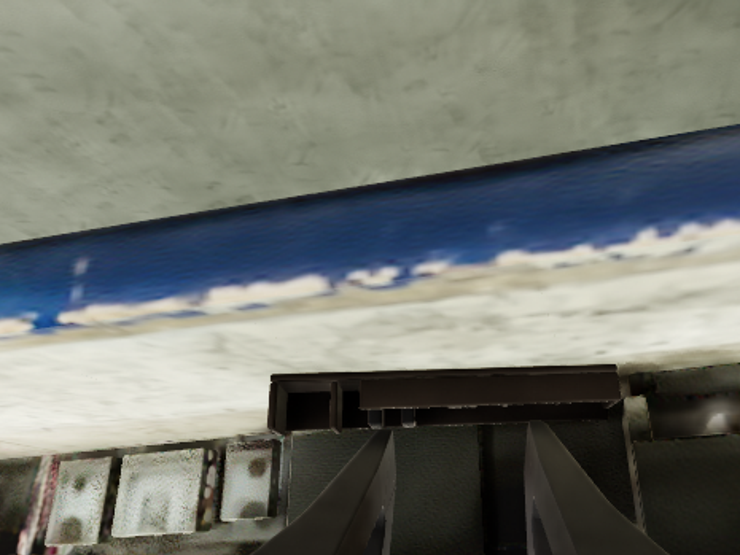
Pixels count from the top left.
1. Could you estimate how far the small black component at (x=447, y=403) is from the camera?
~104 mm
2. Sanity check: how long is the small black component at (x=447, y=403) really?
~64 mm
